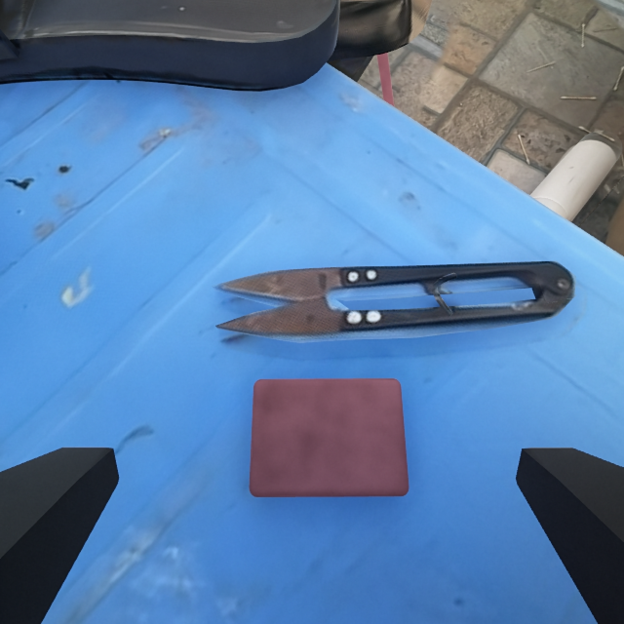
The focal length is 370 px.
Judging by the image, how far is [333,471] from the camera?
0.392 ft

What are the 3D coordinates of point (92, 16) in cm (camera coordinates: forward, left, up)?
(17.3, 10.2, 13.8)

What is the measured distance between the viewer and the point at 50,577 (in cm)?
5.2

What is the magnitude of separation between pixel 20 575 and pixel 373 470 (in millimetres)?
94

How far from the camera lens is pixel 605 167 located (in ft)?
2.35

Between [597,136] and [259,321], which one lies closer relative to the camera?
[259,321]

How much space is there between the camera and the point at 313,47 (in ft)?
0.56

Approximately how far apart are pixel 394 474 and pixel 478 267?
86 mm

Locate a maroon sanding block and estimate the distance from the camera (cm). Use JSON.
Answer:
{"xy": [304, 424], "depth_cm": 12.4}

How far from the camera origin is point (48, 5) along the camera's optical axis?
0.584 ft

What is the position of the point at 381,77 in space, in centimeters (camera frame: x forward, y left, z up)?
(68.4, -12.8, 43.2)

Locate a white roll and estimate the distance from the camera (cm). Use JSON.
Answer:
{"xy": [584, 162], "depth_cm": 69.8}

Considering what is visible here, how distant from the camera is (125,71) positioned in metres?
0.18

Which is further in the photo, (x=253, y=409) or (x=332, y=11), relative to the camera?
(x=332, y=11)

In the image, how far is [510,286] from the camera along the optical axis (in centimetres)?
14.7

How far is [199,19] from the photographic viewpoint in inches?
6.65

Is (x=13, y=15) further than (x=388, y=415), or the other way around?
(x=13, y=15)

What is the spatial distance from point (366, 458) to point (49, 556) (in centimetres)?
8.9

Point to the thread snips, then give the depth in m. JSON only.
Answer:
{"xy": [316, 311], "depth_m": 0.144}
